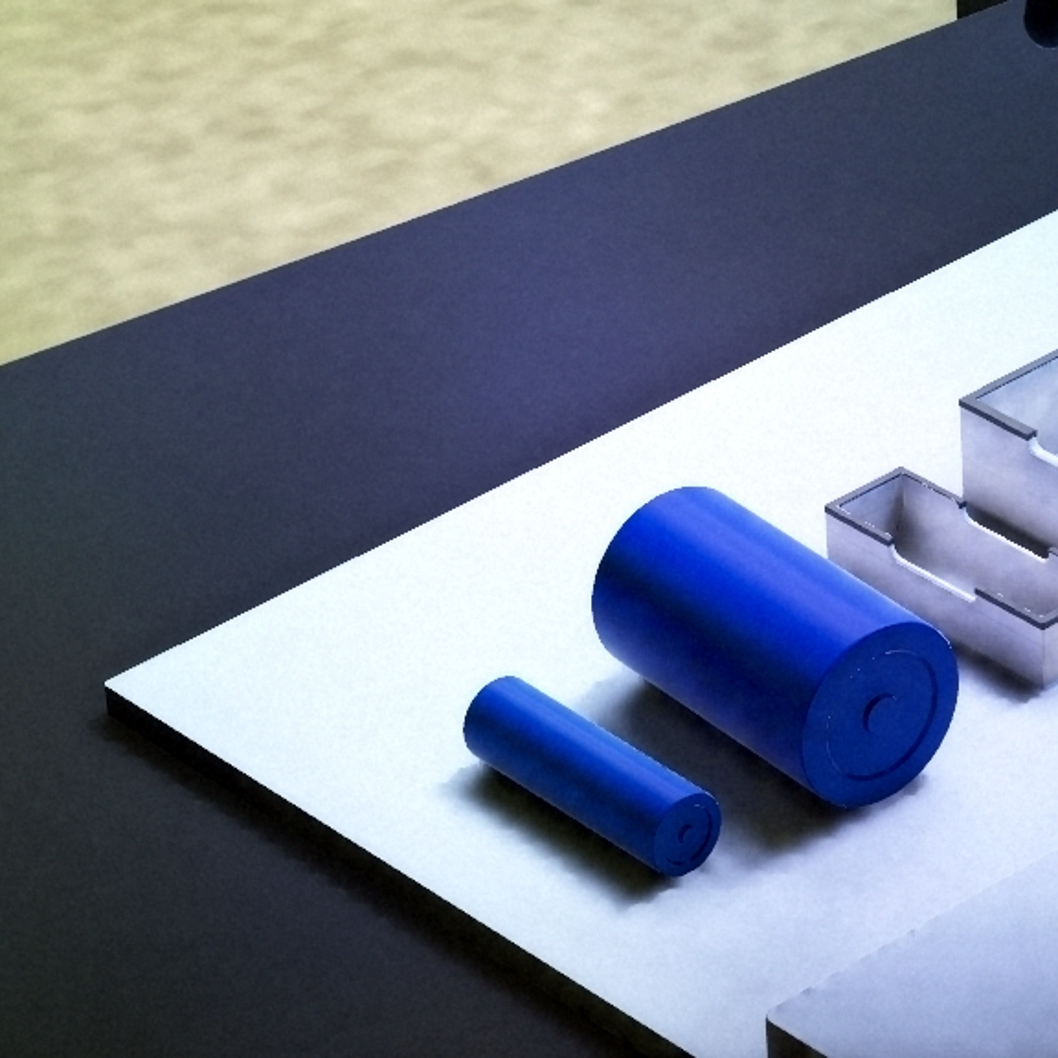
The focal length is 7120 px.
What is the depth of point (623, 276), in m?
1.33
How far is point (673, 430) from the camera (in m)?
1.27
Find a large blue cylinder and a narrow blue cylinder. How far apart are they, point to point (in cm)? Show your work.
Large blue cylinder: pixel (737, 619), depth ≈ 116.1 cm
Narrow blue cylinder: pixel (669, 814), depth ≈ 114.2 cm
Gap across the image ≈ 3.3 cm
Depth gap = 116.1 - 114.2 = 1.9 cm
Straight-line distance = √(gap across the image² + depth gap²) = √(3.3² + 1.9²) = 3.8 cm
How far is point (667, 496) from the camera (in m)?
1.19
